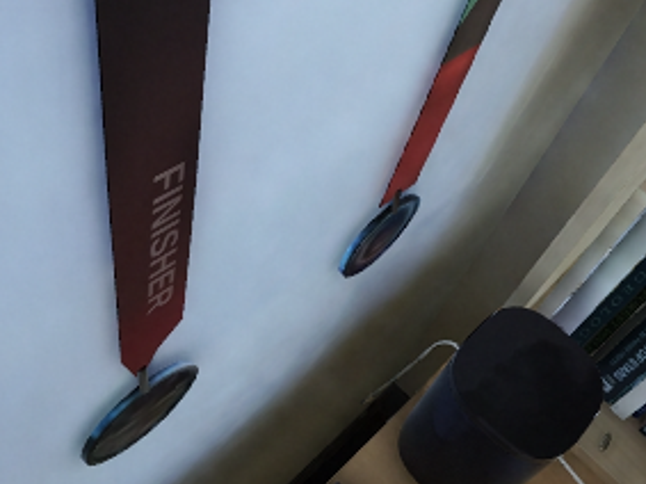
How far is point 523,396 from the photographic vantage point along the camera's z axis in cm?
57.3

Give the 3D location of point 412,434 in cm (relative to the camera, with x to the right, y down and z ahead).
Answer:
(8.0, 17.1, 66.0)

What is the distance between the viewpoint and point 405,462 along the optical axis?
2.243 ft

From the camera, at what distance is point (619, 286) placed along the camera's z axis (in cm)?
64.1

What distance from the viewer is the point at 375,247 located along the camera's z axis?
0.584 meters

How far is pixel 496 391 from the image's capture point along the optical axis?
57.1 centimetres

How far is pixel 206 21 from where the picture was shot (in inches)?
9.71

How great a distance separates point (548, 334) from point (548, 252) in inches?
2.77

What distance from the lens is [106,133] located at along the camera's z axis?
253 mm

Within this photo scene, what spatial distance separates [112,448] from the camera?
47.1 cm

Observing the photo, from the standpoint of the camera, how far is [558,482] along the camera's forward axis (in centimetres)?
70.9

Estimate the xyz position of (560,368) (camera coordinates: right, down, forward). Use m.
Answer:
(0.195, 0.105, 0.593)

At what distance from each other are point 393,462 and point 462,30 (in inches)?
16.93

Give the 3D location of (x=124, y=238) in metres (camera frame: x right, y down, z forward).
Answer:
(-0.073, -0.001, 0.308)
